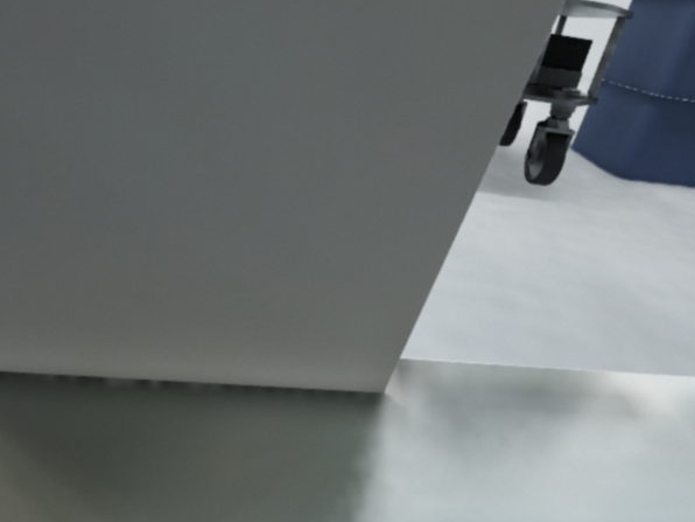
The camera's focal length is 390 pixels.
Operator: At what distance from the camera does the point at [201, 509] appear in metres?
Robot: 0.178 m
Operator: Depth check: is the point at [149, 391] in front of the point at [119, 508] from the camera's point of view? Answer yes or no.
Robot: no
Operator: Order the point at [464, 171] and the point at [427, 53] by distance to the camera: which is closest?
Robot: the point at [427, 53]
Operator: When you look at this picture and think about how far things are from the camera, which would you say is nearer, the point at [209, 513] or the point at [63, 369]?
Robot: the point at [209, 513]
